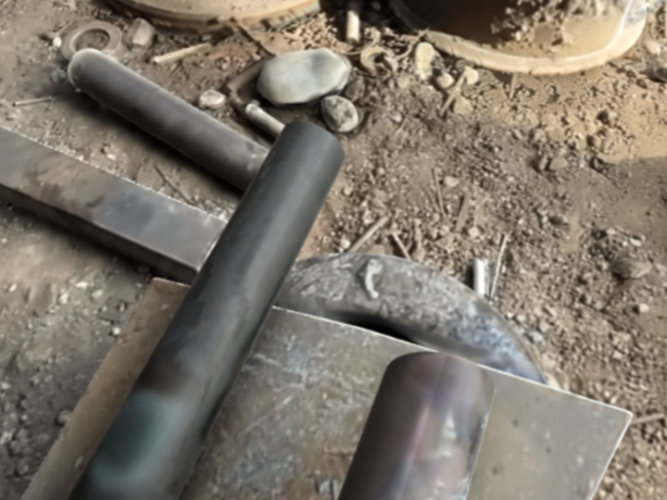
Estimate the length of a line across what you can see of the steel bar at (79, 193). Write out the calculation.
True size ≈ 4.6 cm
Endpoints: (65, 225), (93, 164)
Size in pixels = √((93 - 65)² + (225 - 164)²) = 67 px
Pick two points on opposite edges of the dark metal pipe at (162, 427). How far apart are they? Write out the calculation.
True size ≈ 2.7 cm
Endpoints: (121, 403), (201, 449)
Size in pixels = √((201 - 121)² + (449 - 403)²) = 92 px
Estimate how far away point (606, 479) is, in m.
0.265
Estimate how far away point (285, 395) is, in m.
0.165
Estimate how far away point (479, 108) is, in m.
0.388
